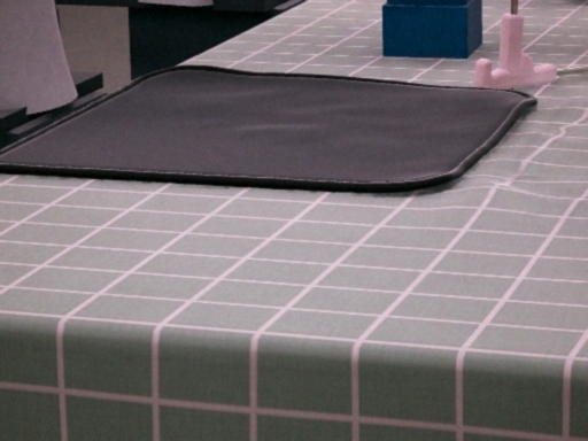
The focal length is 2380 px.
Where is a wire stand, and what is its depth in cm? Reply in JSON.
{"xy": [505, 77], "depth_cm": 161.0}
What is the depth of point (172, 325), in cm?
109.8
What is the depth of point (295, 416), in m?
1.076
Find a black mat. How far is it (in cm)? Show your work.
Position in the image: (149, 145)
Opposite edges: (63, 117), (499, 141)
Apparent span = √((499 - 63)² + (141 - 117)²) = 437 px
Physical span ≈ 28.8 cm
Distance = focal length × physical span / apparent span = 2380 × 28.8 / 437 = 156.9 cm
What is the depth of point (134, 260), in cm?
121.1
